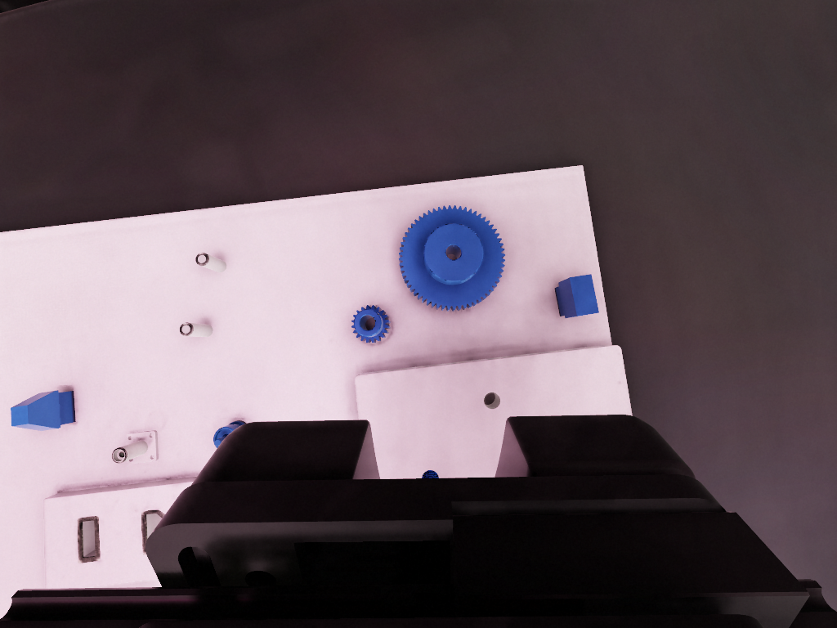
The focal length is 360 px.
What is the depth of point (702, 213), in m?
0.226
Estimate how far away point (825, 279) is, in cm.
22.1
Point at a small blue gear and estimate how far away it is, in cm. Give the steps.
Location: (373, 337)
Opposite edges: (371, 306), (371, 341)
Span in the image = 341 - 306 = 35 px
Real span ≈ 2.0 cm
Depth = focal length × real span / span in the image = 360 × 2.0 / 35 = 20.6 cm
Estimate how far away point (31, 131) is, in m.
0.235
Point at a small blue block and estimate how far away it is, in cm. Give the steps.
Location: (49, 413)
Opposite edges: (40, 392), (45, 430)
Span in the image = √((45 - 40)² + (430 - 392)²) = 38 px
Real span ≈ 2.1 cm
Depth = focal length × real span / span in the image = 360 × 2.1 / 38 = 19.9 cm
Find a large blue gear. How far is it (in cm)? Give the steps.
Location: (420, 271)
Opposite edges: (398, 258), (503, 258)
Span in the image = 503 - 398 = 105 px
Real span ≈ 6.1 cm
Depth = focal length × real span / span in the image = 360 × 6.1 / 105 = 20.9 cm
